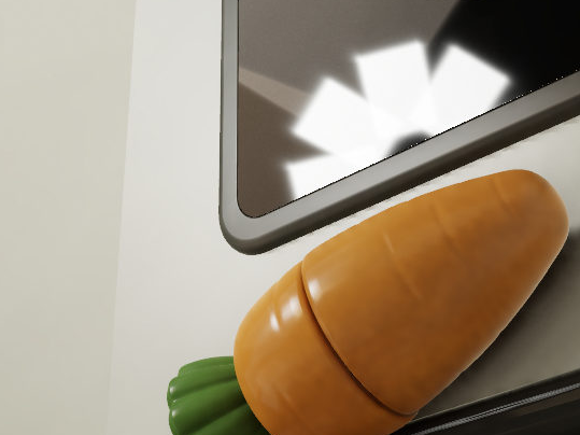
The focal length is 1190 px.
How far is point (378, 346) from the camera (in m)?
0.216
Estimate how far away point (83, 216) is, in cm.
56.1
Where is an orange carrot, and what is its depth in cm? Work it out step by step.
Pixel: (406, 264)
Opposite edges: (405, 201), (490, 345)
Apparent size = sqrt((490 - 405)^2 + (345 - 201)^2) = 167 px
Physical size: about 3.1 cm
Distance = focal length * physical size / apparent size = 1190 * 3.1 / 167 = 22.1 cm
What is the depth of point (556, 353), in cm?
22.7
